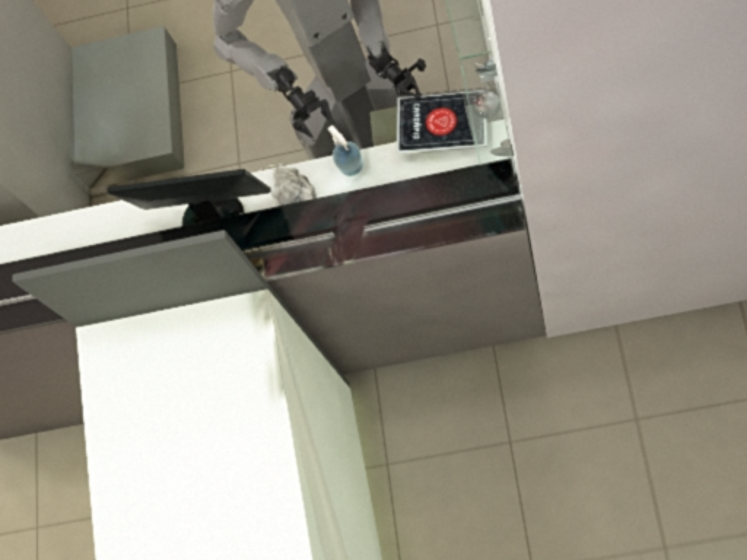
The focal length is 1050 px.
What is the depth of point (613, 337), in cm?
444.7
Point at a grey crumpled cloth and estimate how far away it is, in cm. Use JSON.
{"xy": [296, 191], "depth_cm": 360.8}
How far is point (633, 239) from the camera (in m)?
3.681
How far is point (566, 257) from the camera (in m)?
3.740
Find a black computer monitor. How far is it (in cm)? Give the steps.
Location: (215, 197)
Edge pixels: (138, 207), (271, 189)
Size in pixels = sqrt((271 - 138)^2 + (207 - 189)^2) = 134 px
Physical size: about 45.1 cm
Depth = focal length * physical size / size in pixels = 1050 * 45.1 / 134 = 353.4 cm
